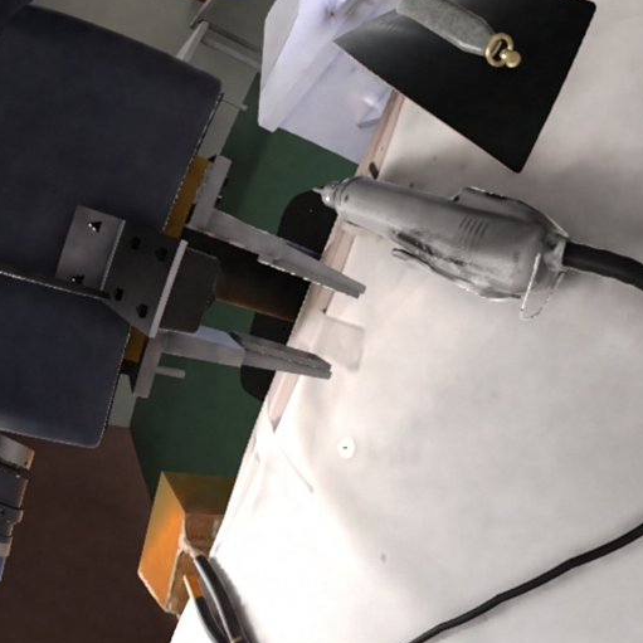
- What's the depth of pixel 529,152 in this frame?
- 193 mm.
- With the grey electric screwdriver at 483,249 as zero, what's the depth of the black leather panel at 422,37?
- 74 mm.
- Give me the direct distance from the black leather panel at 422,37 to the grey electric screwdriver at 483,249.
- 194 mm.
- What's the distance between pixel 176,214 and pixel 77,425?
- 85 mm.
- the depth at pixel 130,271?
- 111 mm.
